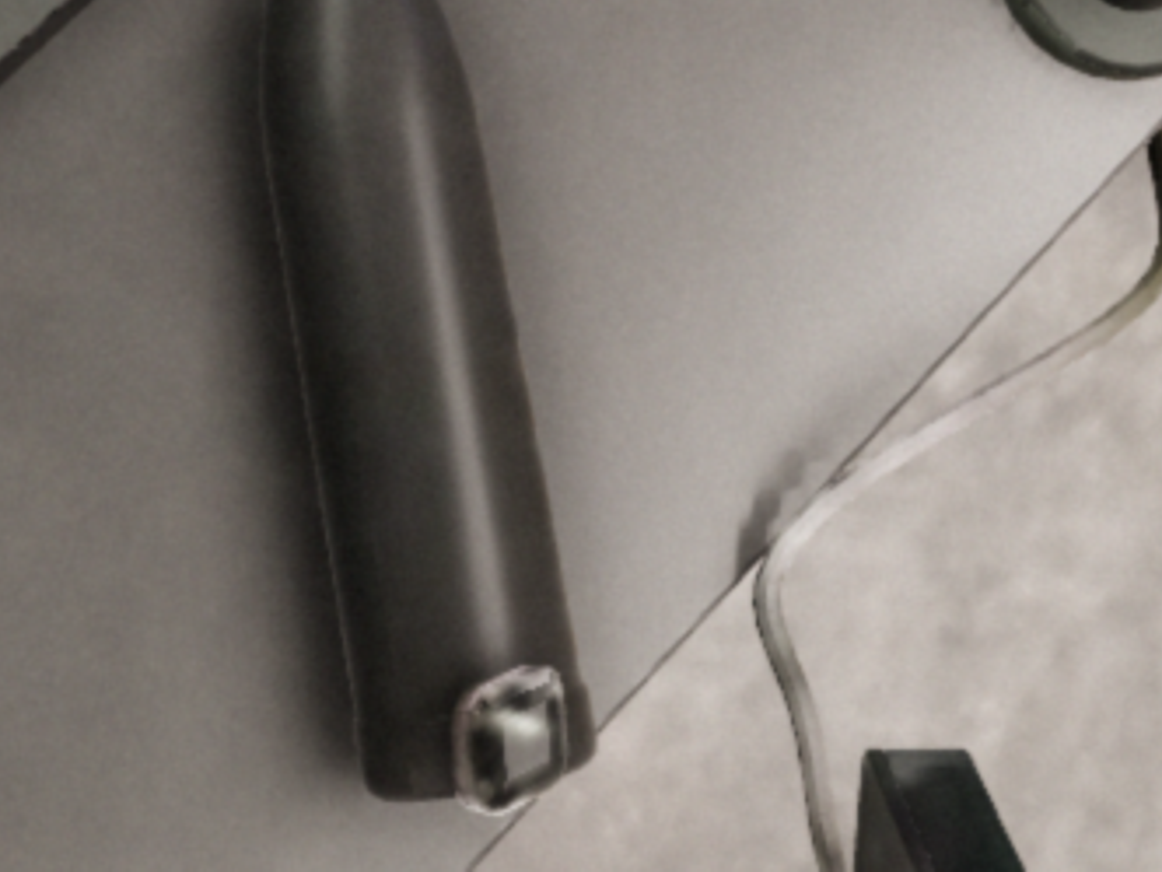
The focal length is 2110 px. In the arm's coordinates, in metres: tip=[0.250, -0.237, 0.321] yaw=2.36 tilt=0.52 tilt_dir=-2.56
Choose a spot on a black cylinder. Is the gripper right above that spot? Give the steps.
Black cylinder: pixel (386, 162)
Where the gripper would land: (150, 664)
Offset right in the picture ≈ 0.037 m
Offset up in the picture ≈ 0.085 m
Picture right, in the arm's axes = (cos(yaw), sin(yaw)) = (cos(2.36), sin(2.36)) = (-0.710, 0.704)
Picture up, in the arm's axes = (-sin(yaw), cos(yaw)) = (-0.704, -0.710)
Move = offset right × picture right + offset up × picture up = 0.037 × (-0.710, 0.704) + 0.085 × (-0.704, -0.710) = (-0.086, -0.034) m
Target = tip + move = (0.250, -0.237) + (-0.086, -0.034) = (0.164, -0.271) m
Distance to move = √((-0.086)² + (-0.034)²) = 0.092 m
Lined up (within 0.02 m)? 0.092 ≥ 0.02, so no
